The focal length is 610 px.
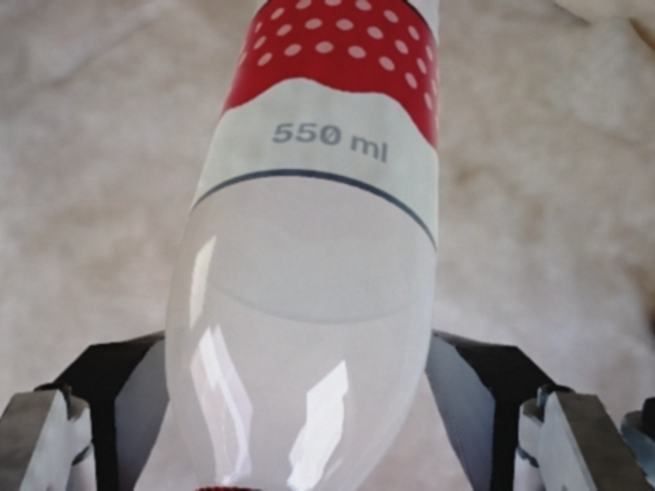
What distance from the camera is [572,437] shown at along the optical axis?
0.067 m

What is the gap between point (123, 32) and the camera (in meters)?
0.738

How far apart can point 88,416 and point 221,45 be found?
659 millimetres

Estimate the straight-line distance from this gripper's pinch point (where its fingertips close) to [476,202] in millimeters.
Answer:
348

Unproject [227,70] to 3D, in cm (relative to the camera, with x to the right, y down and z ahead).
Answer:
(-10.7, -18.7, 64.3)

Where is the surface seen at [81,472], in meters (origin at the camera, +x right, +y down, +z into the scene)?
(-0.035, 0.033, 0.085)

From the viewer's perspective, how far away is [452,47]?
710 mm

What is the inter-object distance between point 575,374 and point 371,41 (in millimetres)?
285

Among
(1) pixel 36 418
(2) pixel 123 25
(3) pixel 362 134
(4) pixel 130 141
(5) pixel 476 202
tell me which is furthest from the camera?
(2) pixel 123 25

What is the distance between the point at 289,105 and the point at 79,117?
529 mm

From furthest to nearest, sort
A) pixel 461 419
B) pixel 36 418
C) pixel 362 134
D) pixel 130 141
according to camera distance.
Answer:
1. pixel 130 141
2. pixel 362 134
3. pixel 461 419
4. pixel 36 418

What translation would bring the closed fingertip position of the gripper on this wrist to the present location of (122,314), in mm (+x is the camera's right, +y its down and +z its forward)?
(-129, 22, 240)

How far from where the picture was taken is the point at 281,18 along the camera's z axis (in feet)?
0.547

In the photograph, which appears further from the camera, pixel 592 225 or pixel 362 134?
pixel 592 225

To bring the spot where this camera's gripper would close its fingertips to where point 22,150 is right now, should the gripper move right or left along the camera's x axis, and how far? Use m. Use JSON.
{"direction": "left", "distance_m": 0.282}

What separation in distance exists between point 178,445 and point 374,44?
255 millimetres

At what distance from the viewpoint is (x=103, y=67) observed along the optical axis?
67.4cm

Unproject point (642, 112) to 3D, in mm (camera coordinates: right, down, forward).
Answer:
(288, -122, 571)

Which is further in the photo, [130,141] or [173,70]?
[173,70]

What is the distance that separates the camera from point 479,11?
0.786m

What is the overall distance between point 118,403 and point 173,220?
39.3cm

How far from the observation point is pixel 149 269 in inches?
16.74

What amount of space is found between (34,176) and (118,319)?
0.677 feet

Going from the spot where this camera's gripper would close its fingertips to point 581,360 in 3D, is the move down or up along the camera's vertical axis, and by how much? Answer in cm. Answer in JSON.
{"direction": "down", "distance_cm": 4.8}

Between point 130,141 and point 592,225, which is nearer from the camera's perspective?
point 592,225

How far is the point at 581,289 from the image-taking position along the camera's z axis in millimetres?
426

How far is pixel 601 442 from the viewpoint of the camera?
65 millimetres
